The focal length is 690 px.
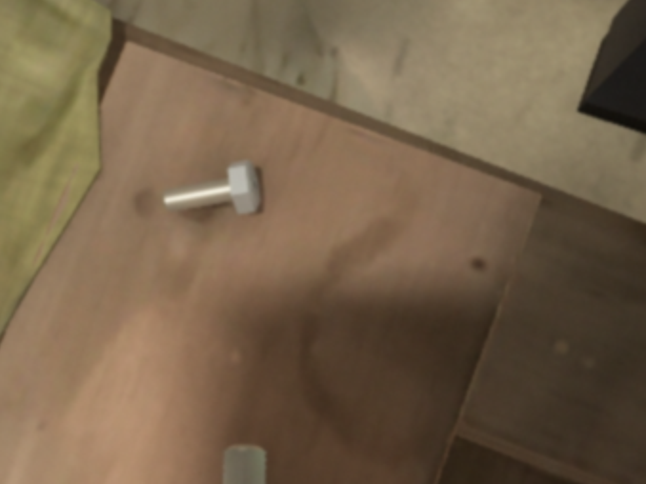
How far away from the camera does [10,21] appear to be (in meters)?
0.165

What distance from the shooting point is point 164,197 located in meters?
0.143

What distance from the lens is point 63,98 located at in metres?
0.159

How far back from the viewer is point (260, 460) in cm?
7.8

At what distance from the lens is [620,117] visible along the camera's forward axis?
45.1cm

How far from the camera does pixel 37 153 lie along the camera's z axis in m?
0.154

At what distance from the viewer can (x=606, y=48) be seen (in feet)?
1.445
